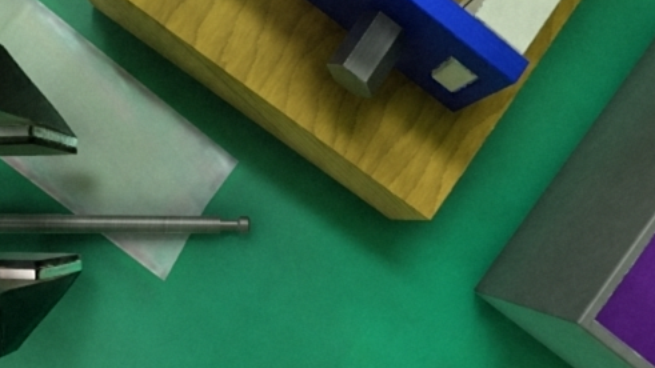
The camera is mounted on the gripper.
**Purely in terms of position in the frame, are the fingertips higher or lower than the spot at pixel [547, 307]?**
higher

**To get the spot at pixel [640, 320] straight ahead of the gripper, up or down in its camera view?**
down

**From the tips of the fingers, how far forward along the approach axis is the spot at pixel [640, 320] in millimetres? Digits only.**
55

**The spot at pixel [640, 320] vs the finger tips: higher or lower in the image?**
lower

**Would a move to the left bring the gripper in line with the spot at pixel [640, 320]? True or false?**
false

